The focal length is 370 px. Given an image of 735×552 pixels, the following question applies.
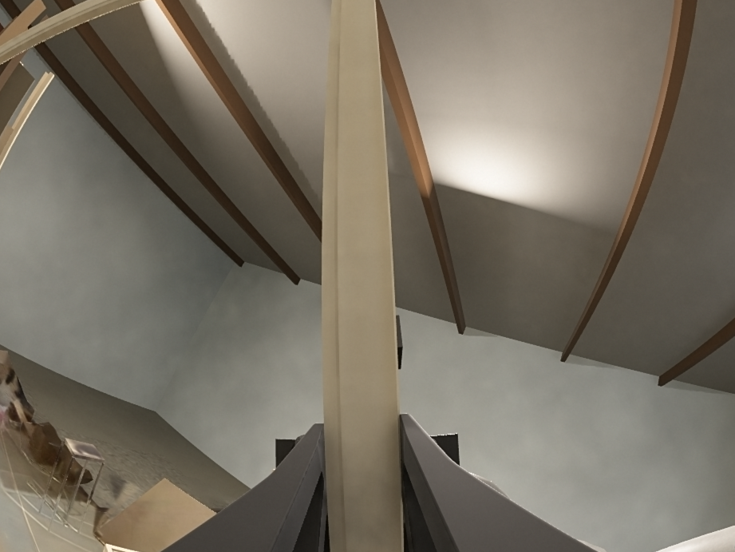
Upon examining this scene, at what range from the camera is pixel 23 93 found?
2.998ft

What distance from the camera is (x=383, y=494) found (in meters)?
0.09

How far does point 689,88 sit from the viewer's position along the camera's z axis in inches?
37.24

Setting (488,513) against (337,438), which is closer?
(488,513)

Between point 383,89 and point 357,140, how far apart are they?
189.3 centimetres

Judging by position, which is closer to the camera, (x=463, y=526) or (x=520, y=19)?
(x=463, y=526)

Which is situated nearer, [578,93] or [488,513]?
[488,513]

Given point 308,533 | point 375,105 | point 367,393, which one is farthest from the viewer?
point 375,105

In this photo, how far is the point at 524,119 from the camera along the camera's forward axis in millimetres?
1555

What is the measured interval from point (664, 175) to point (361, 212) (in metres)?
1.97

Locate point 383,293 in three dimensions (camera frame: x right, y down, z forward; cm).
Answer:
(0.5, 0.5, 11.0)

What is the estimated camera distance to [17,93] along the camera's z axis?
2.931 feet

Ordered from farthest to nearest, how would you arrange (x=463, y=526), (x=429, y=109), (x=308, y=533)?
(x=429, y=109), (x=308, y=533), (x=463, y=526)

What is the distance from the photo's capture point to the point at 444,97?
165.7 cm

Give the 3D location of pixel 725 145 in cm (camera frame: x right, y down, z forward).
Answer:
(158.3, -56.7, 102.4)

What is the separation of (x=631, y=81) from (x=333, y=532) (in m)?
1.71

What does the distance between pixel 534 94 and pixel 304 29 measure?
117.0cm

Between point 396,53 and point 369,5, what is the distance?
1.66m

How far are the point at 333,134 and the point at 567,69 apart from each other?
62.58 inches

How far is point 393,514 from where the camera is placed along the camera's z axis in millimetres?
92

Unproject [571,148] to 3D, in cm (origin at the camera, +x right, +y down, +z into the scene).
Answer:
(100.4, -62.0, 156.1)

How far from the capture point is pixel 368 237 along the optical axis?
0.375 feet

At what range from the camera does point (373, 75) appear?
0.13 metres
